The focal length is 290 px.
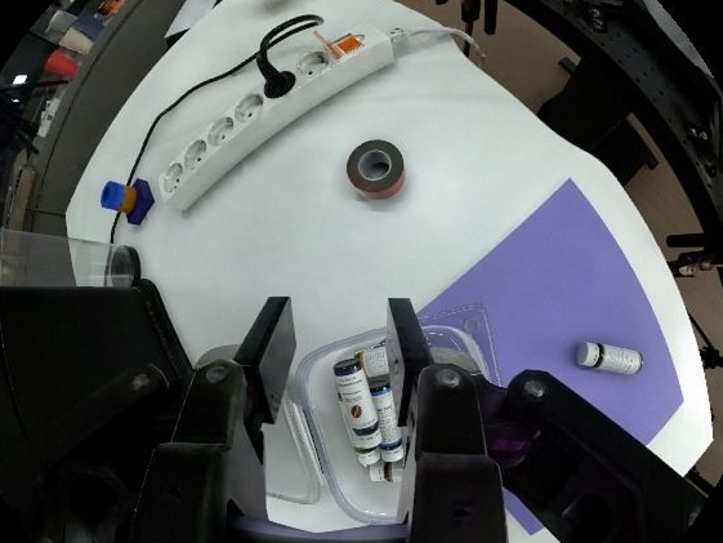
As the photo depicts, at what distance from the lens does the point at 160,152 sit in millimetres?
347

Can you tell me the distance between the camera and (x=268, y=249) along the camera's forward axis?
287 mm

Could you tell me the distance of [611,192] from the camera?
20.8 centimetres

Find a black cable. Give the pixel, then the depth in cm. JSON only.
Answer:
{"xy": [311, 17], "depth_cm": 19.6}

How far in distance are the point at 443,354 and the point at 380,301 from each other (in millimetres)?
188

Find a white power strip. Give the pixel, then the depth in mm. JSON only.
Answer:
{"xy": [334, 54], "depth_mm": 231}

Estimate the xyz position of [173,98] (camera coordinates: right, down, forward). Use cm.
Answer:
(-32.1, -30.4, 35.4)

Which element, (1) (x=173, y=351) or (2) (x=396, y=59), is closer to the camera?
(2) (x=396, y=59)

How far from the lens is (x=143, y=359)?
10.28 inches

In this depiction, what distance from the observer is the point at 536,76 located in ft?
2.915

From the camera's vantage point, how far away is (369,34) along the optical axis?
233 mm

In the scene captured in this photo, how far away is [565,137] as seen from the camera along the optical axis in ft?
1.381

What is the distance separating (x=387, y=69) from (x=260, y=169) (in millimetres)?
186

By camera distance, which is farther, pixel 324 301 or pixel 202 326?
pixel 202 326

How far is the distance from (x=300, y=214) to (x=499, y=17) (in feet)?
5.266

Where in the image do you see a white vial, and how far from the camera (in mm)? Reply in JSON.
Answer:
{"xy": [367, 435], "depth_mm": 208}

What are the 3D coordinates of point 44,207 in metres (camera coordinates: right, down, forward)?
(-1.275, -0.285, 0.609)

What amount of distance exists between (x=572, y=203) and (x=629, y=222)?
79 millimetres

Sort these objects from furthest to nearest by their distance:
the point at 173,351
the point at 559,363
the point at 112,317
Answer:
the point at 173,351
the point at 112,317
the point at 559,363

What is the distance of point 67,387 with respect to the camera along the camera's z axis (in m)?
0.150
